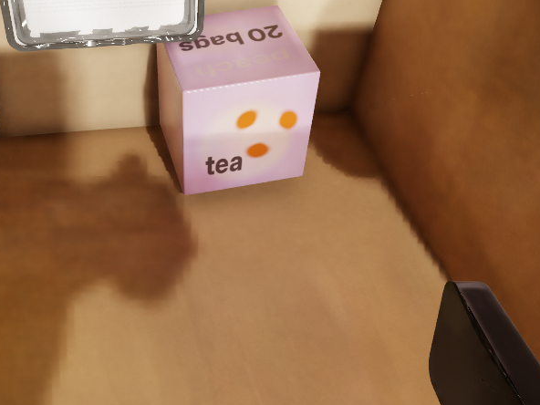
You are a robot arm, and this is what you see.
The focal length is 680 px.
Operator: What's the sideways correction so the jaws line up with the small pink box located at column 221, row 116 in inches?
Robot: Just about 0.4 inches right.
Operator: What depth would a depth sensor at the camera report for the small pink box located at column 221, row 116 in inches?
Robot: Somewhere near 11.8 inches.
Operator: Estimate how much forward motion is left before the fingertips draw even with point column 109, row 273. I need it in inches.
Robot: About 5.7 inches along the axis.
Operator: From the tips of the fingers, how far is it to point column 418, row 40 in inches?
Robot: 9.5 inches, roughly.
Operator: Can you confirm the jaws are lined up with point column 109, row 273 to within 2 inches?
Robot: No.
Operator: Would you say point column 364, row 195 is left or right of the gripper?
Robot: I'm going with right.
